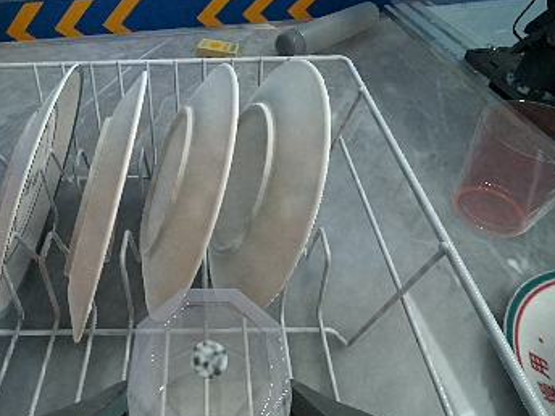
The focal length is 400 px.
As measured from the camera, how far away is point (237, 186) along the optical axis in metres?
0.28

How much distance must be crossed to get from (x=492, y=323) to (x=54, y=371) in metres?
0.26

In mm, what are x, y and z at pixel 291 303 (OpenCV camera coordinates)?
(6, 70, 325)

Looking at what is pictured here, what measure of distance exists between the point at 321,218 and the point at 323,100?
0.18 metres

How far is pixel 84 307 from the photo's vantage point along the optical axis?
7.68 inches

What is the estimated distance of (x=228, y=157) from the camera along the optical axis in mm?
201

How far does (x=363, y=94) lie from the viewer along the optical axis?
31.6cm

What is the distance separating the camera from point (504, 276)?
0.37 meters

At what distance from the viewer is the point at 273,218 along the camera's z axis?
8.84 inches

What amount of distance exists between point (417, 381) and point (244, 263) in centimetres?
14.5

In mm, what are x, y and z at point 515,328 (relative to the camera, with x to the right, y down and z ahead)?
(153, 76, 319)

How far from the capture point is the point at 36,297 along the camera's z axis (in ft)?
0.97

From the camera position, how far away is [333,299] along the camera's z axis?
0.33m

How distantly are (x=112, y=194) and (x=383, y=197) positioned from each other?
0.29 meters

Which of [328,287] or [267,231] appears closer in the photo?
[267,231]

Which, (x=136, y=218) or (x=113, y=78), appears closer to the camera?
(x=136, y=218)

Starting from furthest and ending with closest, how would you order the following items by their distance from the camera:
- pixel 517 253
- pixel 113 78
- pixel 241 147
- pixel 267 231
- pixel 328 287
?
1. pixel 113 78
2. pixel 517 253
3. pixel 328 287
4. pixel 241 147
5. pixel 267 231
